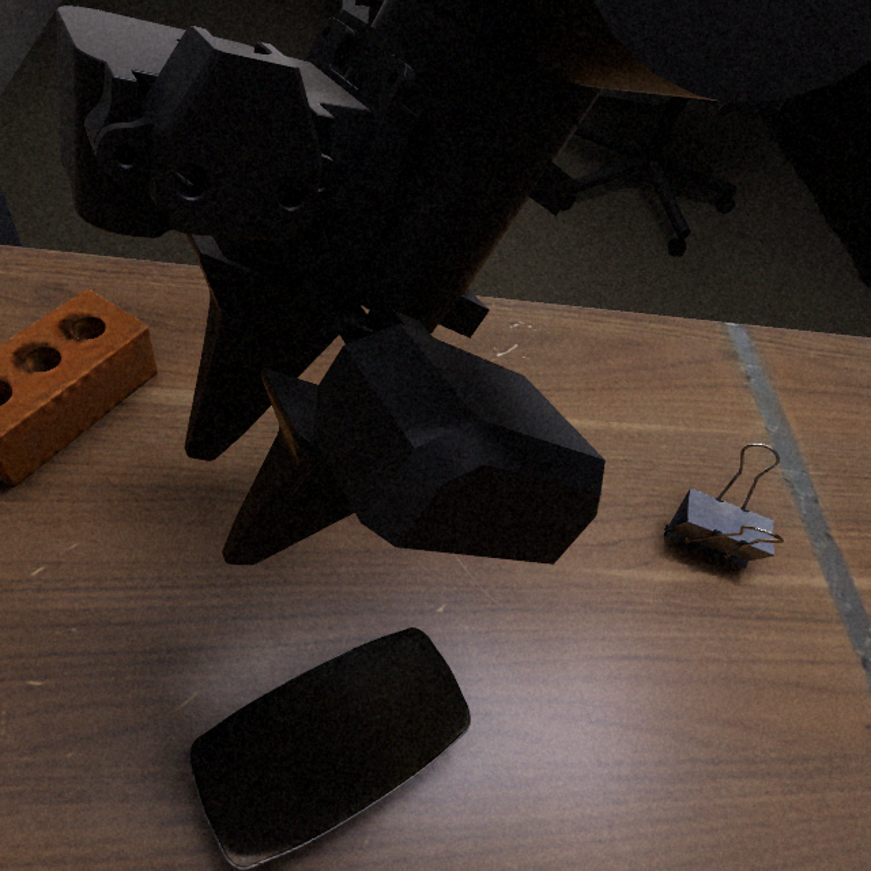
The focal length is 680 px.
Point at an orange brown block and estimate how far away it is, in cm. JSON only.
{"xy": [70, 366], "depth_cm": 34.7}
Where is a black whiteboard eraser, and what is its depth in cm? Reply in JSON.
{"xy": [351, 704], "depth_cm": 29.0}
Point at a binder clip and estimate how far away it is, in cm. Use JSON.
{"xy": [723, 519], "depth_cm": 38.4}
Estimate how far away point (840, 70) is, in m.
0.09
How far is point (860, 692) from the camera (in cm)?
37.1
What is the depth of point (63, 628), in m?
0.31
